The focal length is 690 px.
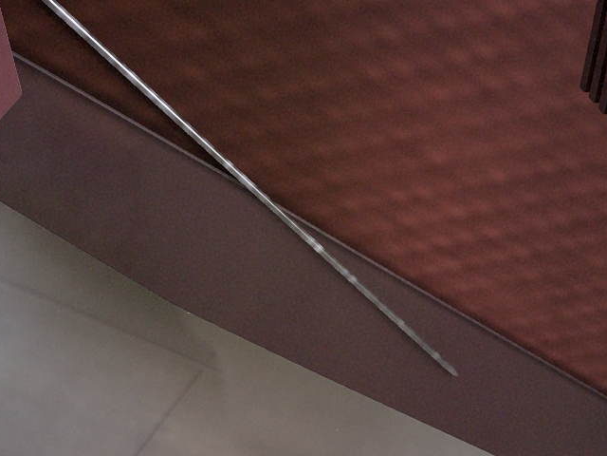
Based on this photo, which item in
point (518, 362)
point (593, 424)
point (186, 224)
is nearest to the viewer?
point (186, 224)

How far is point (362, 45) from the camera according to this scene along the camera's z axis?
19.5cm

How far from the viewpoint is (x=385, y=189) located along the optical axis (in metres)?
0.220

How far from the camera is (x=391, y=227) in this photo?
0.749 feet

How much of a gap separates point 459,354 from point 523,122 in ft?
0.308

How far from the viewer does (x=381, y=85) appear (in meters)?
0.202

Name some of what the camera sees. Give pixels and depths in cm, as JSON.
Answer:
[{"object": "grey metal knitting needle", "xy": [194, 133], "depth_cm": 20.2}]

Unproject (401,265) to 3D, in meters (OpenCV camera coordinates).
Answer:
(0.034, 0.013, 0.237)

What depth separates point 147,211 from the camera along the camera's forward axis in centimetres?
21.8

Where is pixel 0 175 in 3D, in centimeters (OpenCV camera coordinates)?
(-9.1, -1.6, 20.8)

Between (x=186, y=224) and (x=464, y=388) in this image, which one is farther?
(x=464, y=388)

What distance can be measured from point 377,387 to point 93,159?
0.445 ft

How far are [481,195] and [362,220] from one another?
0.039 m

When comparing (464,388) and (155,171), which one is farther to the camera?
(464,388)

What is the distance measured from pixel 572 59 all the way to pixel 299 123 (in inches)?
3.23

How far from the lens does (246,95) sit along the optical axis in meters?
0.201

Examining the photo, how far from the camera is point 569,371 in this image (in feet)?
0.884

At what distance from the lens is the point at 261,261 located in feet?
0.758
